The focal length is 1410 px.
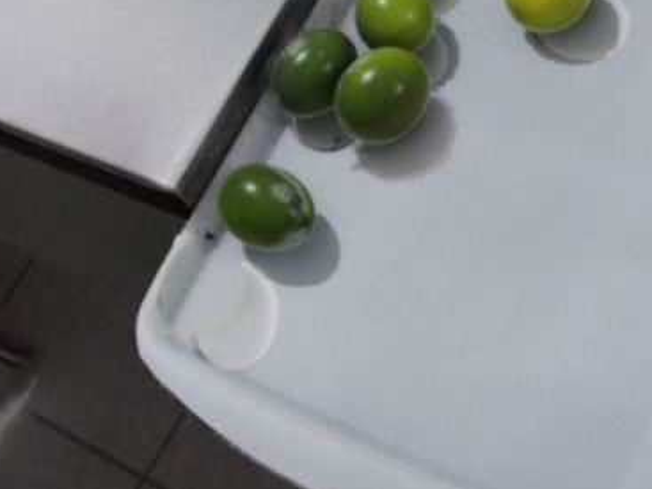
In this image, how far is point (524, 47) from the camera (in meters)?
0.834

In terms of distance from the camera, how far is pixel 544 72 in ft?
2.702

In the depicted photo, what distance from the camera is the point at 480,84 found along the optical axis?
83.2 cm

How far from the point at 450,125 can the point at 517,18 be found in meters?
0.074

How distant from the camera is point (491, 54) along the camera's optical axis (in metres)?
0.839

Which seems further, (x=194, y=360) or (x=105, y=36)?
(x=105, y=36)

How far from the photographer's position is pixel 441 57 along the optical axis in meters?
0.847

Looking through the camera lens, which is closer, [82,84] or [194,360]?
[194,360]

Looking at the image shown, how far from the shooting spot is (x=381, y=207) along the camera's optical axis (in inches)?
32.08

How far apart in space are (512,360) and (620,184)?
0.388ft

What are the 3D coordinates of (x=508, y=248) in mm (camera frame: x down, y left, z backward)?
(2, -102, -782)

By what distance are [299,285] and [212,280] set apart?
5.4 cm

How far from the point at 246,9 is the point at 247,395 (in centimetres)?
24.4

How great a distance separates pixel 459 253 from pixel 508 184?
5.0cm

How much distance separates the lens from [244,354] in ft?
2.620

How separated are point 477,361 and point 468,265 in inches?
2.26

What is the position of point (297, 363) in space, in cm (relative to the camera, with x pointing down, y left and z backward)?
(6.6, 1.6, -78.7)

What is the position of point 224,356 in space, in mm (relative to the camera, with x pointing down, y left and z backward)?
(63, 57, -802)

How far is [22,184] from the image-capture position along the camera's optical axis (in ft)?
5.912

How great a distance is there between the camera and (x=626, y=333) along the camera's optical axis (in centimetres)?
74.2
